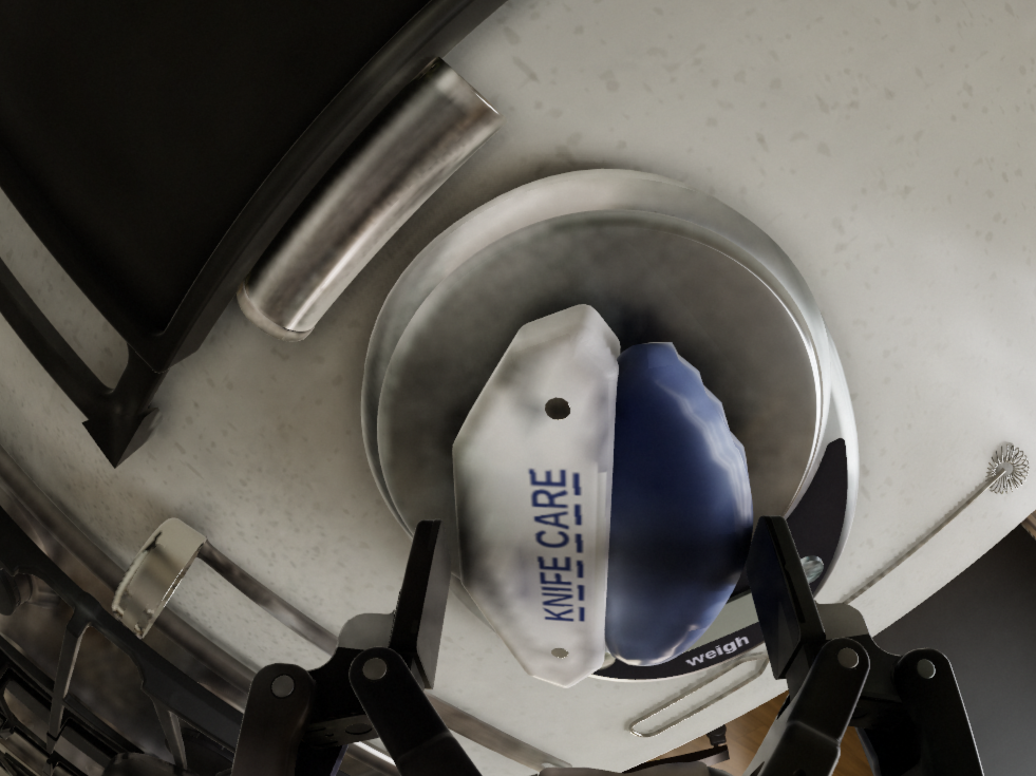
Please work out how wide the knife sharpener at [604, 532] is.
Approximately 7.0 cm.

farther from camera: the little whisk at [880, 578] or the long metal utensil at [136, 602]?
The little whisk.

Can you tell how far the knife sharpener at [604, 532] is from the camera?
Approximately 12.9 cm.

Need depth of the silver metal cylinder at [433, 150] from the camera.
Approximately 12.1 cm.

